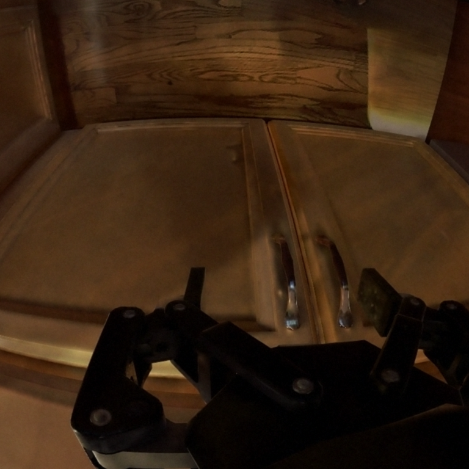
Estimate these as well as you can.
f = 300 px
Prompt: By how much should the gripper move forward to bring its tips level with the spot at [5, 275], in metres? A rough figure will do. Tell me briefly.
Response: 0.11 m more.

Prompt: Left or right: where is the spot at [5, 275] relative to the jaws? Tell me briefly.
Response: Easy: left.

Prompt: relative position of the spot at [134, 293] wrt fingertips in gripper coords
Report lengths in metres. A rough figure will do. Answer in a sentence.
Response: I'd say 0.13 m to the left, 0.07 m down and 0.11 m forward.

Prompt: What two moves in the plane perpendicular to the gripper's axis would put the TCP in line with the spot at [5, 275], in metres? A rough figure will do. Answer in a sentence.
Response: The in-plane displacement from the gripper axis to the spot at [5, 275] amounts to 0.31 m to the left and 0.07 m down.

